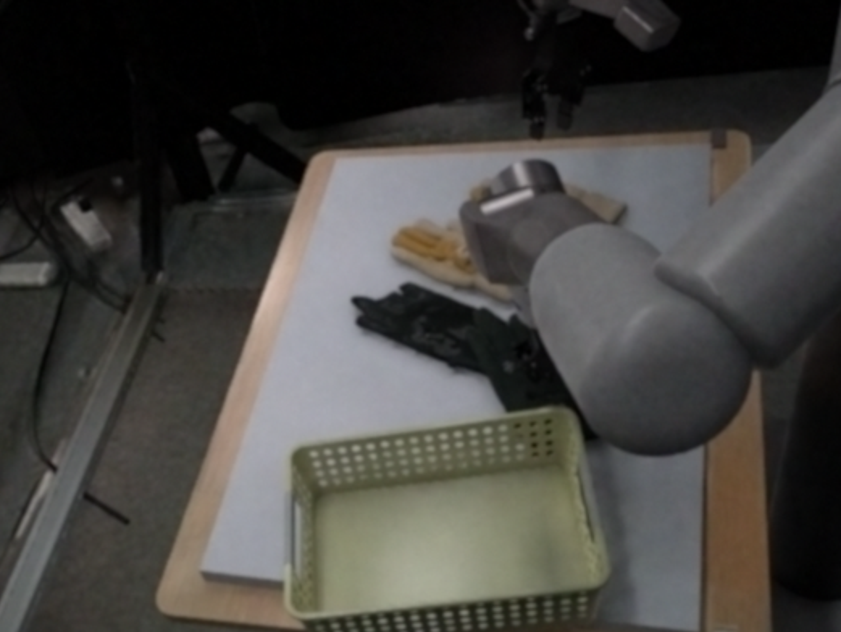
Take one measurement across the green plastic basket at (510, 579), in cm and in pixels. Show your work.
True size ≈ 29.2 cm
Opposite edges: (284, 545), (600, 513)
Apparent size = √((600 − 284)² + (545 − 513)²) = 318 px
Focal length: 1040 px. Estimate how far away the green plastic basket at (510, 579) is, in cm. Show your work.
Depth = focal length × true size ÷ apparent size = 1040 × 29.2 ÷ 318 = 95.5 cm
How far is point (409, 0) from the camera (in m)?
2.10
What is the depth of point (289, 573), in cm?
97.1
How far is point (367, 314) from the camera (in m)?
1.27
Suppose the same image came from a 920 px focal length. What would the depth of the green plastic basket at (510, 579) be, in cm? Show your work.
Depth = focal length × true size ÷ apparent size = 920 × 29.2 ÷ 318 = 84.5 cm
